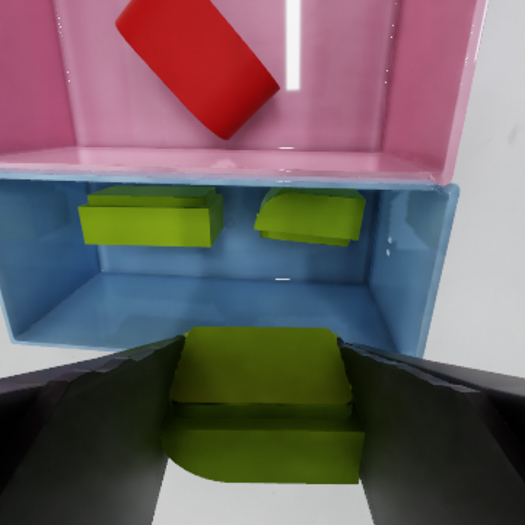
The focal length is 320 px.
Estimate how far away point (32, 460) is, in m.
0.032
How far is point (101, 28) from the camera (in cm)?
15.8
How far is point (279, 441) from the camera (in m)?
0.073
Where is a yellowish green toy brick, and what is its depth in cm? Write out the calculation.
Position in the image: (260, 429)
Opposite edges: (167, 405), (355, 405)
Apparent size = 355 - 167 = 188 px
True size ≈ 4.2 cm
Depth = focal length × true size / apparent size = 320 × 4.2 / 188 = 7.1 cm
